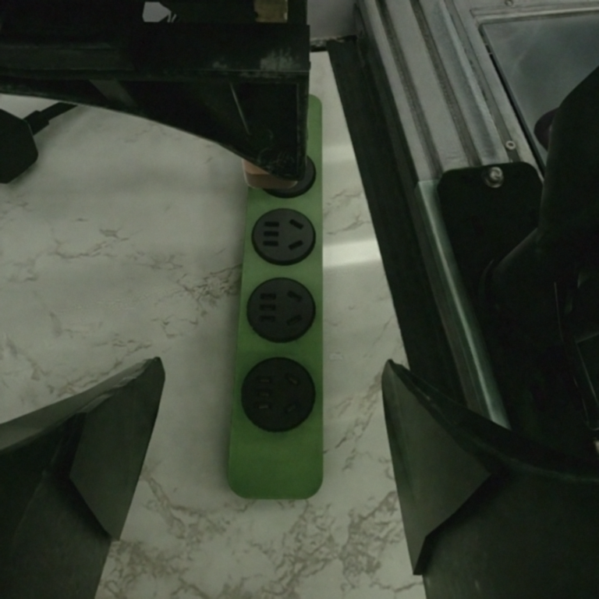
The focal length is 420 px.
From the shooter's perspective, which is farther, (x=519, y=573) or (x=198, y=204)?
(x=198, y=204)

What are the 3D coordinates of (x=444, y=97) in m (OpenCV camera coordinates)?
(0.112, -0.156, 0.327)

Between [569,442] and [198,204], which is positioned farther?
[198,204]

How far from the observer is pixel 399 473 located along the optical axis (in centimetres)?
12.7

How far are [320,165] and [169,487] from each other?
0.20 metres

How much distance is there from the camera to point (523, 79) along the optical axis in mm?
332

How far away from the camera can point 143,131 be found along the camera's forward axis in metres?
0.31

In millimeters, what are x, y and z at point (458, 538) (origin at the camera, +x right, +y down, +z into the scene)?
(34, 51, 91)

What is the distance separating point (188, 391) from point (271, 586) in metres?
0.11

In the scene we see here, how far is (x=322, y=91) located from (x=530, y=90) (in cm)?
16.1

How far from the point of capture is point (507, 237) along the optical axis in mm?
270

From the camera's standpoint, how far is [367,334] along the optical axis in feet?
0.84

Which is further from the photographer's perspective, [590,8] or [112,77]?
[590,8]

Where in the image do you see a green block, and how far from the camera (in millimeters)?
(272, 262), 238 millimeters

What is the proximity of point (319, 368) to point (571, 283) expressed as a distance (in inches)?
4.66

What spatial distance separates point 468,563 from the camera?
0.09m

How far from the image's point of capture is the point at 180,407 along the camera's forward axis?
23.7cm

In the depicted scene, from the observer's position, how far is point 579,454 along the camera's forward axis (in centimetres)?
22.3
